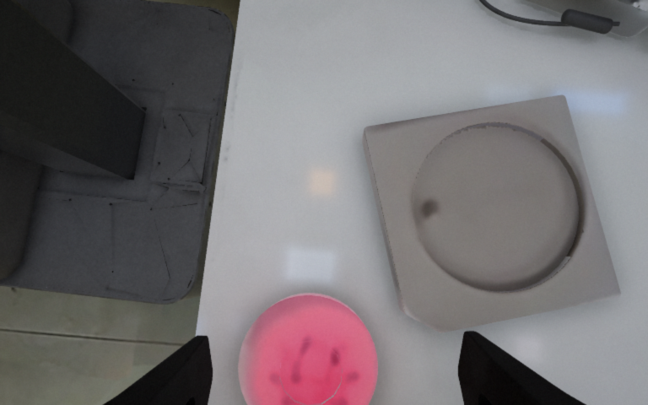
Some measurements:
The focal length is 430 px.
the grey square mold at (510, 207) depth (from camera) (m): 0.162
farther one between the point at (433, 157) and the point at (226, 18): point at (226, 18)
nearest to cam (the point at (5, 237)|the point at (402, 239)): point at (402, 239)
